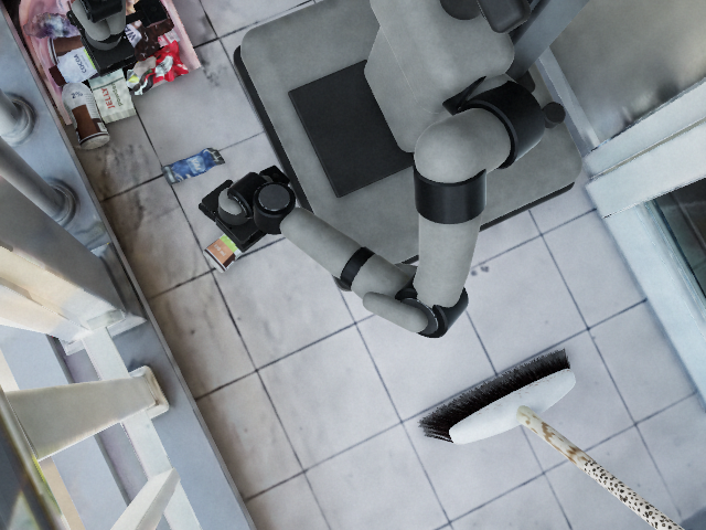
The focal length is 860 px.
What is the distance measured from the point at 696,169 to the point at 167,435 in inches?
36.92

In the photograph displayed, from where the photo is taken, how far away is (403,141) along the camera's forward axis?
138.9cm

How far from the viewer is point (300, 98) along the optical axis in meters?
1.441

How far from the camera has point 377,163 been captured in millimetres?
1442

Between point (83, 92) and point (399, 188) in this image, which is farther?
point (83, 92)

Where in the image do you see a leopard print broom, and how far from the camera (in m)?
(537,395), 1.499 m

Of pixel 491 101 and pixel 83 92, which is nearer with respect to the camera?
pixel 491 101

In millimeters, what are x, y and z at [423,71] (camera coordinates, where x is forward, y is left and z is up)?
(1062, -87, 239)

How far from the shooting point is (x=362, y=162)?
4.721ft

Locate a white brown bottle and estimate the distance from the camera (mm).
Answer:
[88,125], 1545 mm

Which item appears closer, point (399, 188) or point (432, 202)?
point (432, 202)

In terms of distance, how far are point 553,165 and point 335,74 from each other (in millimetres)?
405

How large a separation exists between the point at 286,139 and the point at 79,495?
0.658 metres

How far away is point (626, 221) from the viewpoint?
160.9 cm

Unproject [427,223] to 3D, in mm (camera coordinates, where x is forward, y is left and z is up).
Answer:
(1059, -92, 51)

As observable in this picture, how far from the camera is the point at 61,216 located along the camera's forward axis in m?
1.393

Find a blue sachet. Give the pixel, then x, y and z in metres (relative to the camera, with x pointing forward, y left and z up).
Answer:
(171, 170), at (1.602, 0.338, 0.176)

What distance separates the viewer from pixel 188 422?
140.0cm

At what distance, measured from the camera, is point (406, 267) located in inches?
49.46

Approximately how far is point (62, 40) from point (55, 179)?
0.299m
